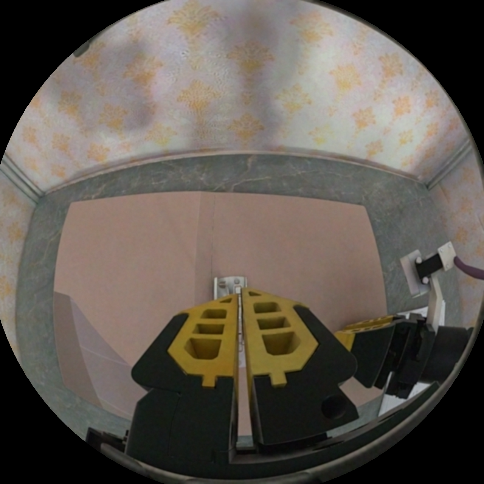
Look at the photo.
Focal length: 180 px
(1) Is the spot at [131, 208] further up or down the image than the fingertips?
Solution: Up.
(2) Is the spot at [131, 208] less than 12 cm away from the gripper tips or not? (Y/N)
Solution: N.
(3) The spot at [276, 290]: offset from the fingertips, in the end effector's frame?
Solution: 4.3 cm right, then 5.8 cm down, then 6.5 cm forward.
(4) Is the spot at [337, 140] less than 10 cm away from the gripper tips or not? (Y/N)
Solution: N.
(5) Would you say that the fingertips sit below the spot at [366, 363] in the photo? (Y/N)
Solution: N.
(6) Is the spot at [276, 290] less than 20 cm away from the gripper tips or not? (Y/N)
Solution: Y.
